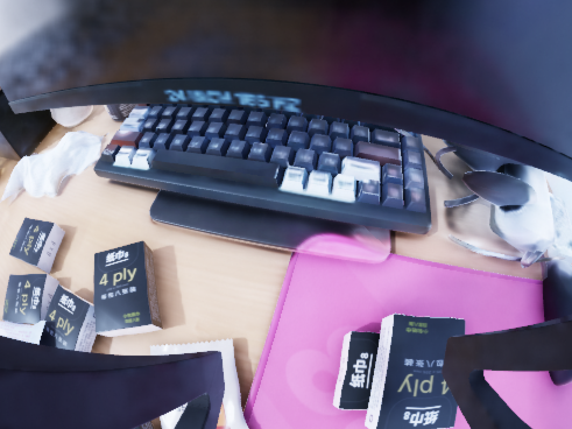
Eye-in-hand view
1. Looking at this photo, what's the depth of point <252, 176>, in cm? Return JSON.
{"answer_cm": 19.3}
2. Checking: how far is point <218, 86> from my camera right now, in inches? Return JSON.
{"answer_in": 4.6}
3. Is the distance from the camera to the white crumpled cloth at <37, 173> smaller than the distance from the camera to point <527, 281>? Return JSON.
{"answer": false}
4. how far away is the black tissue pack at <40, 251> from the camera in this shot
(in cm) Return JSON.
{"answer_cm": 16.4}
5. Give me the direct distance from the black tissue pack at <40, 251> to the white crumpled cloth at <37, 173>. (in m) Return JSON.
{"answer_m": 0.121}
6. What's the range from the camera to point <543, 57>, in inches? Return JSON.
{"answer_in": 2.2}
